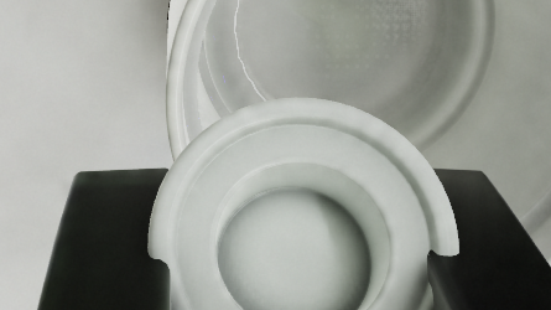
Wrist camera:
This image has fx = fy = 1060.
### Which one is deeper in the image, point (228, 287) or point (353, 14)?
point (353, 14)

### If you measured straight from point (275, 141) to the green marker seen at (312, 221) with a ruler, what would you get in cm? Digits only.
0.7

### What's the spatial distance between point (176, 228) and point (103, 109) in cm? Digits only.
24.5

### please estimate depth for the green marker seen at (312, 221)
[cm] Digits only.
6.9

### Am I right that point (472, 32) is closer to the camera than point (275, 141), or not? Reply YES or NO.
NO

### Range to point (94, 10) in cm? Digits only.
29.5

